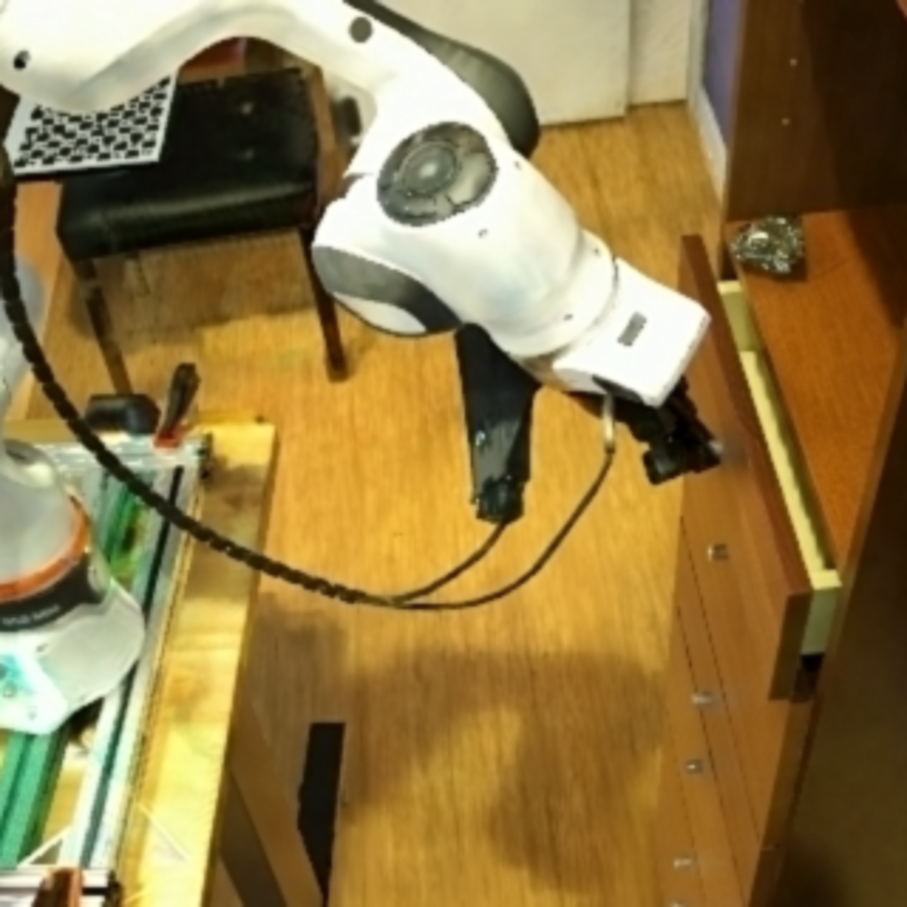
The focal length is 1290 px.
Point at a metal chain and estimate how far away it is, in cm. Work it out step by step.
Location: (789, 233)
Edge pixels: (734, 242), (804, 242)
Span in the image = 804 - 734 = 70 px
Actual span: about 4.8 cm
Depth = focal length * actual span / span in the image = 1290 * 4.8 / 70 = 88.5 cm
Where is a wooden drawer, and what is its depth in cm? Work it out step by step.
Location: (695, 633)
Edge pixels: (677, 546), (768, 898)
Span in the image = sqrt((768 - 677)^2 + (898 - 546)^2) = 364 px
Actual span: about 34.6 cm
Depth = focal length * actual span / span in the image = 1290 * 34.6 / 364 = 122.6 cm
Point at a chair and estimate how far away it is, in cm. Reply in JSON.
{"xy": [250, 131], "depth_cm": 226.8}
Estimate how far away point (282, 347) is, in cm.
259.3
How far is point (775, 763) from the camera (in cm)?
94.0
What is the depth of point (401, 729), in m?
1.982
